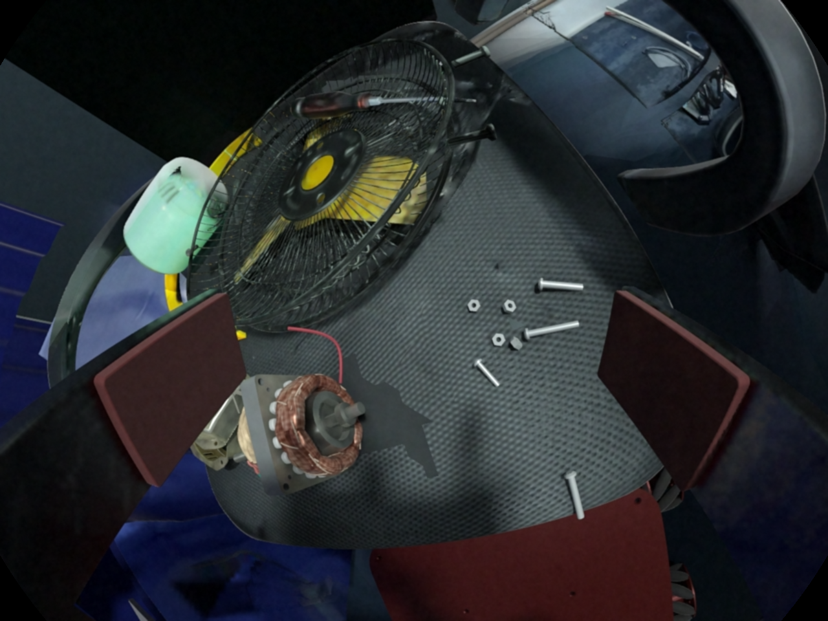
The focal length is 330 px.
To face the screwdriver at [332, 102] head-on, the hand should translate 8.4 centimetres left and 12.0 centimetres up.
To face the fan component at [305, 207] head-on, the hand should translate 10.1 centimetres left and 2.0 centimetres up.
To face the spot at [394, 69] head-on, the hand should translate 3.2 centimetres left and 17.5 centimetres up.
